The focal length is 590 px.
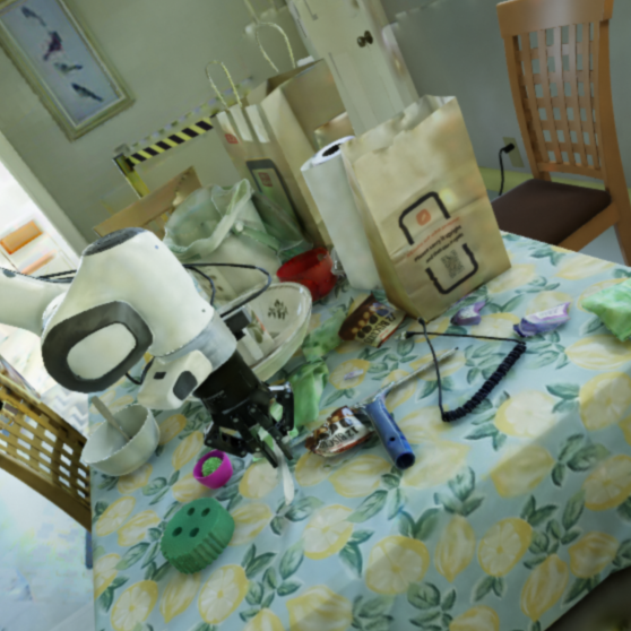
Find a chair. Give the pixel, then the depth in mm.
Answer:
(552, 224), 1561 mm

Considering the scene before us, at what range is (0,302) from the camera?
2.201ft

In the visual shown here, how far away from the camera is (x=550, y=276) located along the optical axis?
0.919m

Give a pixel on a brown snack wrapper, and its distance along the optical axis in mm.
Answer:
(344, 425), 818 mm

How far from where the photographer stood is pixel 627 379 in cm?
70.0

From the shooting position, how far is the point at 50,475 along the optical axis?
1475 millimetres

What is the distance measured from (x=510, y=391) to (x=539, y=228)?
0.932m

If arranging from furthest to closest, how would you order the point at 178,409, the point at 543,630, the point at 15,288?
1. the point at 178,409
2. the point at 543,630
3. the point at 15,288

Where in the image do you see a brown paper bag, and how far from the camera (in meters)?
[404, 223], 0.898 meters

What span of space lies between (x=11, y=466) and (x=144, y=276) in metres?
0.994

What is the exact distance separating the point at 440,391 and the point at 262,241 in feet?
1.957

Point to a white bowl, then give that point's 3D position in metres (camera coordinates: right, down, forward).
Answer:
[105, 439], at (-0.401, 0.237, 1.117)

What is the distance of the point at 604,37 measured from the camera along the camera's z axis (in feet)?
4.628

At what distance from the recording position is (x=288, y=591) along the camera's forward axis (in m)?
0.667

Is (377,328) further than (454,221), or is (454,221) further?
(377,328)

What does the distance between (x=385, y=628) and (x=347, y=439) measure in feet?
0.794

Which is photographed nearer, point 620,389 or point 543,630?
point 620,389

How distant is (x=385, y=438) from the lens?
757 mm

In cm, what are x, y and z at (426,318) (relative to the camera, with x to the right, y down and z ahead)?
(18.2, 0.6, 96.9)

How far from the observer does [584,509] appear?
73.7cm

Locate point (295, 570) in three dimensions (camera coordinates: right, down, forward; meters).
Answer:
(-0.024, 0.305, 0.688)
